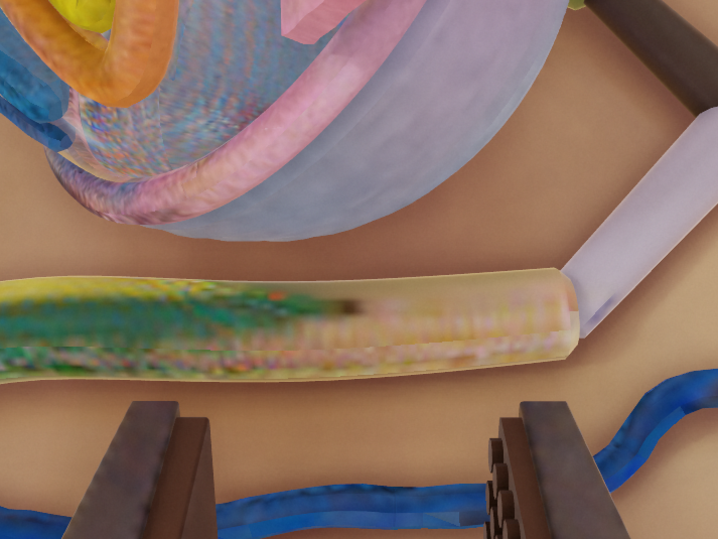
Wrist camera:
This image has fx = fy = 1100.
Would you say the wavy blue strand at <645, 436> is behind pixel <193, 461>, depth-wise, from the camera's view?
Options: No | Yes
Yes
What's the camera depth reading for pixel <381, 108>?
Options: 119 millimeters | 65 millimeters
119 millimeters
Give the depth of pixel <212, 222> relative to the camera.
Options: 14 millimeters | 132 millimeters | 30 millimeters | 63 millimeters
132 millimeters
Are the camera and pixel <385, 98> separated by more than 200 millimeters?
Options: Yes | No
No
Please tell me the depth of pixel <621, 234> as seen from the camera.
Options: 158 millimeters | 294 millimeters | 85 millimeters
158 millimeters
